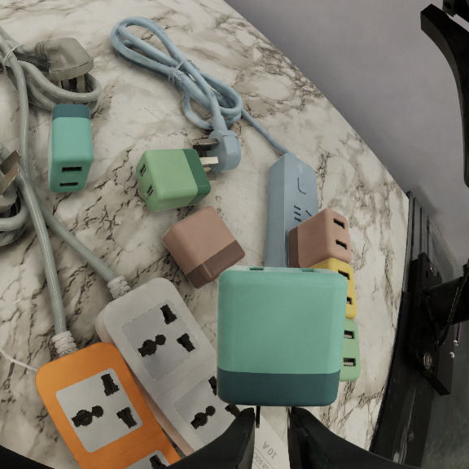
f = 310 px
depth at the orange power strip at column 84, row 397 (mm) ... 115
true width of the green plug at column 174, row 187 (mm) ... 51
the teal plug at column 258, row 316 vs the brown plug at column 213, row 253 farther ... brown plug
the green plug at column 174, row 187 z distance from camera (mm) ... 205
